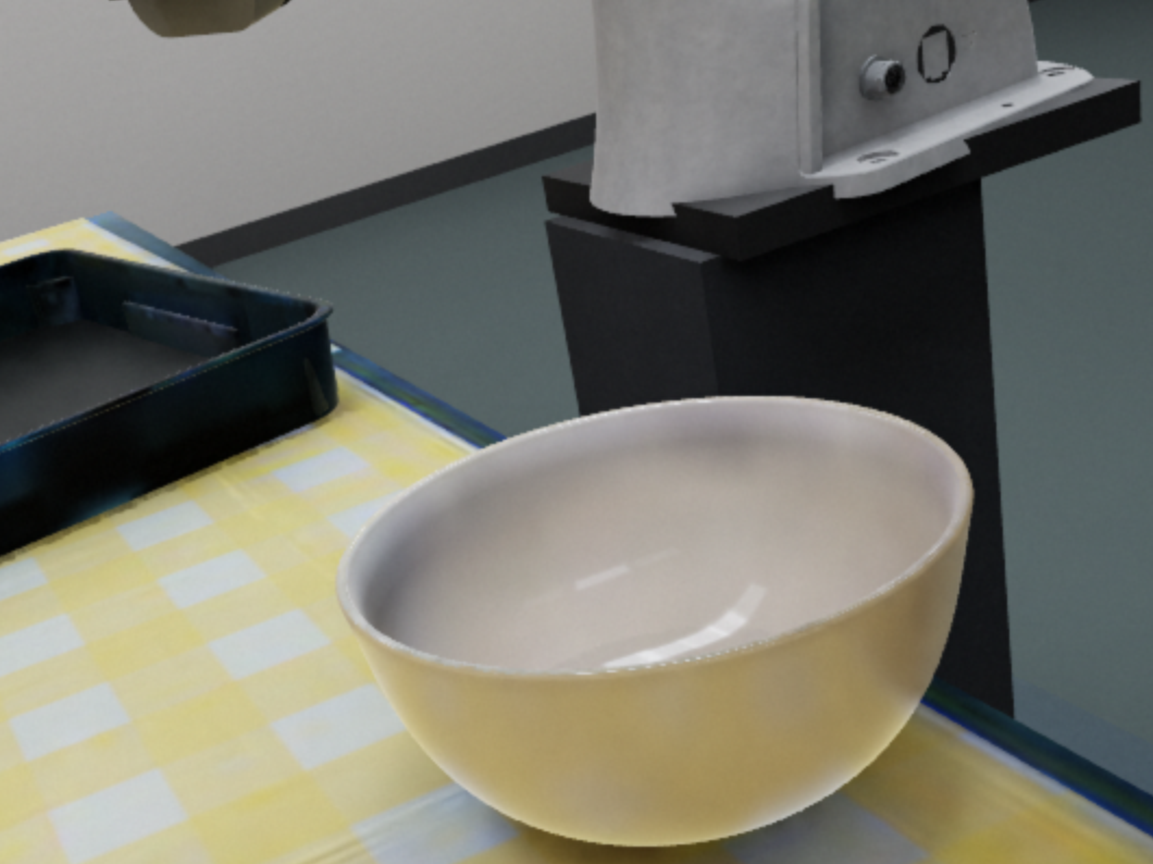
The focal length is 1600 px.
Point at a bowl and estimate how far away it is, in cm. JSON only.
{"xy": [518, 593], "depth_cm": 35.3}
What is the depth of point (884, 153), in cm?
65.8
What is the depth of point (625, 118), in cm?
68.3
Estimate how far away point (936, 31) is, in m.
0.668
